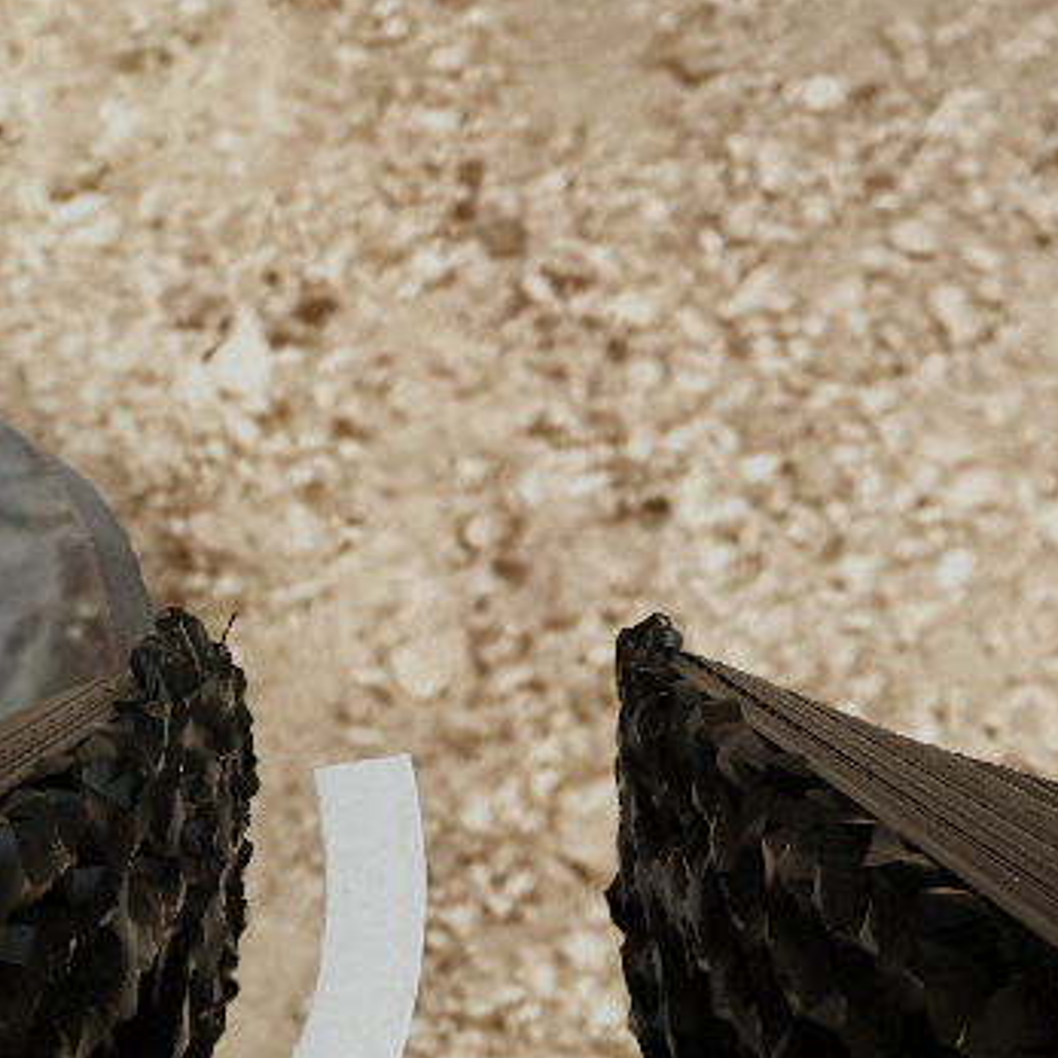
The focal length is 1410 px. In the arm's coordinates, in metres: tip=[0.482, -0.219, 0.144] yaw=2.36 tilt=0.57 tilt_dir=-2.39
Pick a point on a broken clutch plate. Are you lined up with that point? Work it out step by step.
Broken clutch plate: at (373, 894)
Going straight down, the gripper lands at: (418, 727)
Error right in the image: about -0.004 m
Error up in the image: about -0.014 m
Image right, in the arm's axes = (cos(yaw), sin(yaw)) = (cos(2.36), sin(2.36)) = (-0.710, 0.704)
Image up, in the arm's axes = (-sin(yaw), cos(yaw)) = (-0.704, -0.710)
Move = error right * image right + error up * image up = -0.004 * (-0.710, 0.704) + (-0.014) * (-0.704, -0.710) = (0.013, 0.007) m
New position = tip + move = (0.482, -0.219) + (0.013, 0.007) = (0.495, -0.212) m
Distance to move = sqrt(0.013^2 + 0.007^2) = 0.015 m
Lined up (within 0.02 m)? 0.015 < 0.02, so yes
